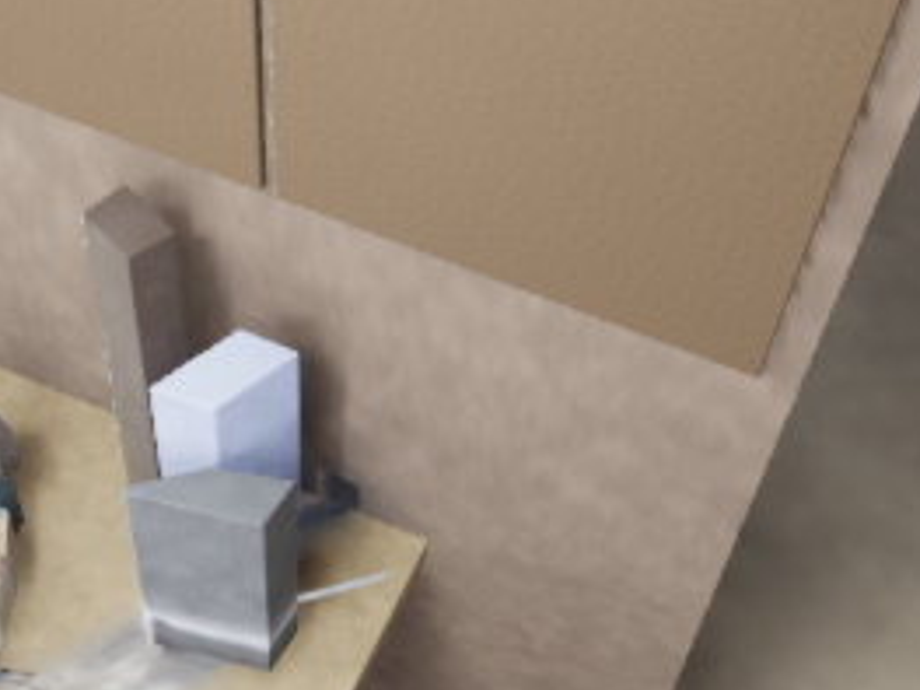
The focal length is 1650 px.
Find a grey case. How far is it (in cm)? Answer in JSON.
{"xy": [208, 520], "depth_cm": 128.2}
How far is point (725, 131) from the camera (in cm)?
102.5
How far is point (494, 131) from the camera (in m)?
1.104
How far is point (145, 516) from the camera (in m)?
1.299
